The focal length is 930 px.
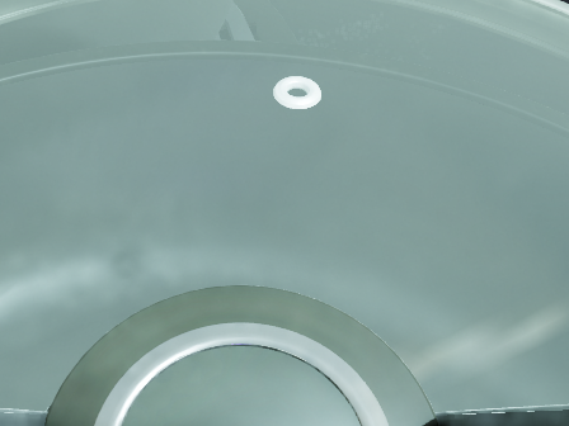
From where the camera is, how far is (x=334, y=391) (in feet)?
0.342

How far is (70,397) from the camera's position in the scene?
103 mm

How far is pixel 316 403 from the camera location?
0.337 feet

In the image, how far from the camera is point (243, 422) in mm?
101

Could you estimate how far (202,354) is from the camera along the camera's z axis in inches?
4.16

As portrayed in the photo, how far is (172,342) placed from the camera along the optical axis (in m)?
0.106

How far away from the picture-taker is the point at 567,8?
0.200 meters
